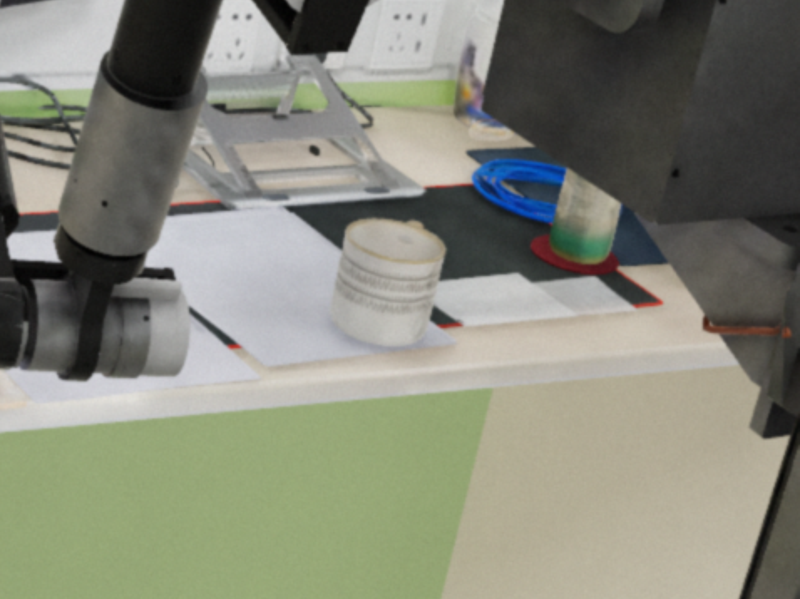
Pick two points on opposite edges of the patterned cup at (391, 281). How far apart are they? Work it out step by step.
True size ≈ 8.5 cm
Edge pixels: (338, 270), (436, 291)
Apparent size = √((436 - 338)² + (291 - 270)²) = 100 px
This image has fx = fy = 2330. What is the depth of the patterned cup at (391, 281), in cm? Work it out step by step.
Depth = focal length × true size / apparent size = 2330 × 8.5 / 100 = 198.1 cm
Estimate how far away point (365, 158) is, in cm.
233.5
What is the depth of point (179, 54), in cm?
135.4
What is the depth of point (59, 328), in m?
1.487
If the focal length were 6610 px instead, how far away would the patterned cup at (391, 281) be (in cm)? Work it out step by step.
Depth = focal length × true size / apparent size = 6610 × 8.5 / 100 = 561.9 cm
